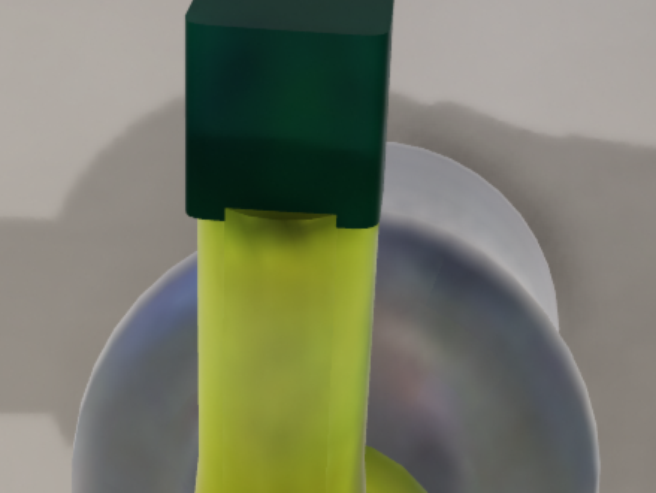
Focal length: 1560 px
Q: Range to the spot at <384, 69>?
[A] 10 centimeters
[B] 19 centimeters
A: [A]
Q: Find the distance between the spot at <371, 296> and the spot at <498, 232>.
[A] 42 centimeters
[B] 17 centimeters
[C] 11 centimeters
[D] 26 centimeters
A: [B]
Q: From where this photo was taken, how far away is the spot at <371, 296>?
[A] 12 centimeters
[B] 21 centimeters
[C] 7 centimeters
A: [A]
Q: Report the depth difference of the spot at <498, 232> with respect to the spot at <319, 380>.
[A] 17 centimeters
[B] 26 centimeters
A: [A]
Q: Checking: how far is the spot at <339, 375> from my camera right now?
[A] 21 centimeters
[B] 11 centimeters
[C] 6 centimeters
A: [B]
